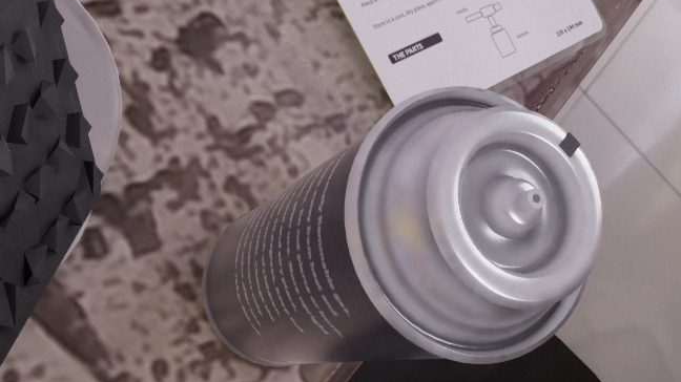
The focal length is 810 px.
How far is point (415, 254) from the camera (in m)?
0.170
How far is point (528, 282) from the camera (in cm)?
16.7
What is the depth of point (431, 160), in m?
0.175
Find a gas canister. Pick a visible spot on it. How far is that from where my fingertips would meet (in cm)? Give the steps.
Where the fingertips would meet: at (405, 82), depth ≈ 7.3 cm
Gas canister: at (422, 246), depth ≈ 16.9 cm
Ahead = object depth - fingertip depth = 16.9 - 7.3 = 9.6 cm
Right of the fingertips ≈ 0.4 cm
Down from the fingertips ≈ 3.2 cm
Distance = √(ahead² + right² + down²) = √(9.6² + 0.4² + 3.2²) = 10.1 cm
